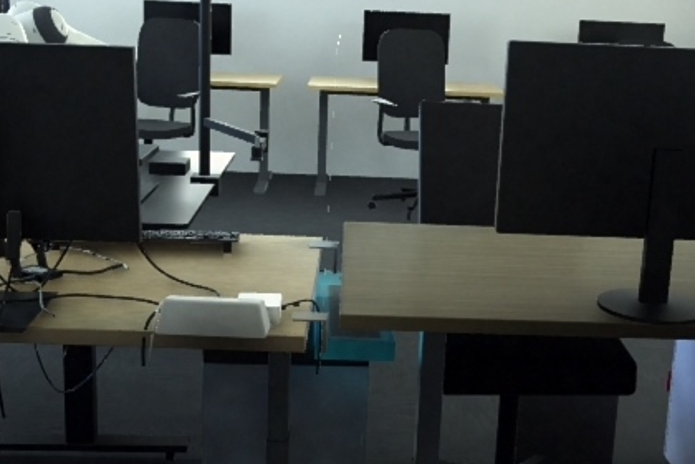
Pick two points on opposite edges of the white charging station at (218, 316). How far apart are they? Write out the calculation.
Actual span ≈ 19.0 cm
Opposite edges: (158, 314), (269, 319)
Span in the image = sqrt((269 - 158)^2 + (319 - 314)^2) = 111 px
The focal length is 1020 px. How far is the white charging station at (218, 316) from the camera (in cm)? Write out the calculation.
Distance = focal length * actual span / span in the image = 1020 * 19.0 / 111 = 174.6 cm
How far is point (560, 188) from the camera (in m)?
1.846
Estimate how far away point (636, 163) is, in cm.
184.2
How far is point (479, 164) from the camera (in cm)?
266.0
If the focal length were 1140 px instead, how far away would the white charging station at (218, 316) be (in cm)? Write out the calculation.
Distance = focal length * actual span / span in the image = 1140 * 19.0 / 111 = 195.1 cm
